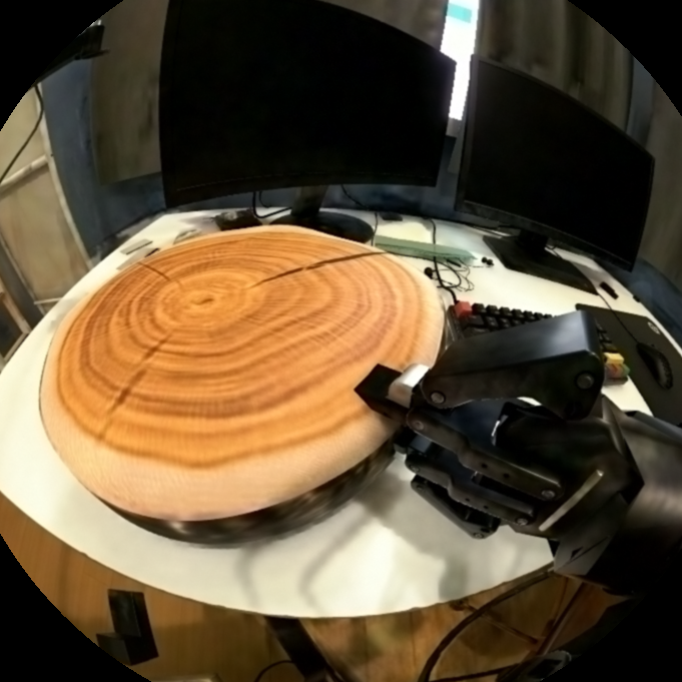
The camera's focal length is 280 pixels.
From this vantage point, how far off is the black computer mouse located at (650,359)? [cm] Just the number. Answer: 26.6
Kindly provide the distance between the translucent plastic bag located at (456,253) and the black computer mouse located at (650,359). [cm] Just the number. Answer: 44.6
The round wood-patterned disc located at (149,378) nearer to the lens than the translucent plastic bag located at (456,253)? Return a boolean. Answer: true
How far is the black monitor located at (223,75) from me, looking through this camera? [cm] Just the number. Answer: 21.1
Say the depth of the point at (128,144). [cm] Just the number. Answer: 42.8
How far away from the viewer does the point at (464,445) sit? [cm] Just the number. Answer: 8.6
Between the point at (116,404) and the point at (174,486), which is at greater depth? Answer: point at (116,404)
